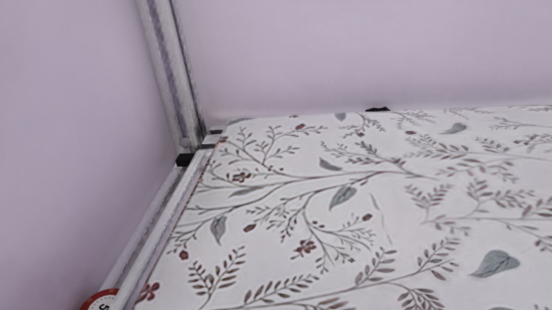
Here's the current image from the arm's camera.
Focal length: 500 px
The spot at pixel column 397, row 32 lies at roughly 48.0 cm from the camera.
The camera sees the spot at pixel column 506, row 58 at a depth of 47.8 cm.
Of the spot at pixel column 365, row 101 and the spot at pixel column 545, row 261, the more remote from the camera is the spot at pixel column 365, row 101.
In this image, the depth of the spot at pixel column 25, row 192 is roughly 32.5 cm.
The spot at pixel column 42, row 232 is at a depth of 34.1 cm.
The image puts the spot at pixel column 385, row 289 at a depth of 29.8 cm.
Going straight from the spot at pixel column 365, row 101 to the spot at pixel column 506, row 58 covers 13.9 cm.
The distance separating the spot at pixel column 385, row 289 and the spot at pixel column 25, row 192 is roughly 23.6 cm.
